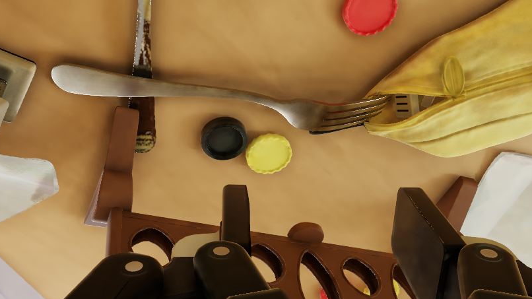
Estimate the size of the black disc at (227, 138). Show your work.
Real size ≈ 3.2 cm
Edge pixels: (199, 138), (248, 138)
Size in pixels = 248 − 199 = 49 px
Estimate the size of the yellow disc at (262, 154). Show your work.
Real size ≈ 3.1 cm
Edge pixels: (246, 160), (290, 146)
Size in pixels = √((290 − 246)² + (160 − 146)²) = 46 px
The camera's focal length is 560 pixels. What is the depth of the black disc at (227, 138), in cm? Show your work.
Depth = focal length × real size ÷ size in pixels = 560 × 3.2 ÷ 49 = 36.6 cm
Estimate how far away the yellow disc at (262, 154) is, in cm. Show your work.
Depth = focal length × real size ÷ size in pixels = 560 × 3.1 ÷ 46 = 37.7 cm
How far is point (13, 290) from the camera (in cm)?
43.8
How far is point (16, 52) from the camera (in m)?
0.32
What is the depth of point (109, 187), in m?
0.34
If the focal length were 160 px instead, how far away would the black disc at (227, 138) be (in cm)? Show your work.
Depth = focal length × real size ÷ size in pixels = 160 × 3.2 ÷ 49 = 10.4 cm
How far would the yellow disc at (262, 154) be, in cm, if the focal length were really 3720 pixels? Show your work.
Depth = focal length × real size ÷ size in pixels = 3720 × 3.1 ÷ 46 = 250.7 cm
